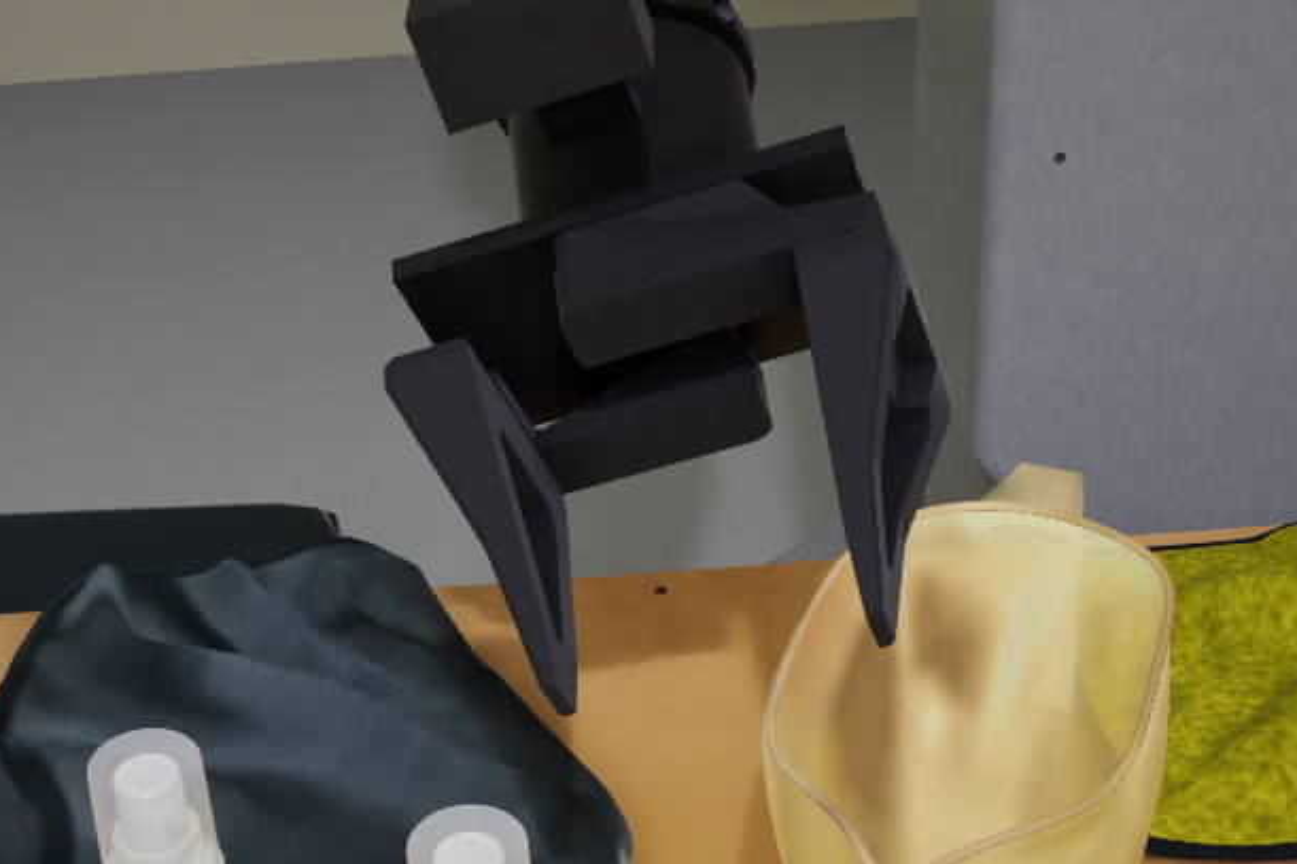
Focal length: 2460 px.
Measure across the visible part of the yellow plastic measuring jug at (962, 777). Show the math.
True span ~ 8.9 cm
Endpoints: (762, 741), (1154, 812)
Apparent span = sqrt((1154 - 762)**2 + (812 - 741)**2) = 398 px
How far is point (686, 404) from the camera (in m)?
0.55
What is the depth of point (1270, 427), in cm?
89.9
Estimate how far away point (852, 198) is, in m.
0.51
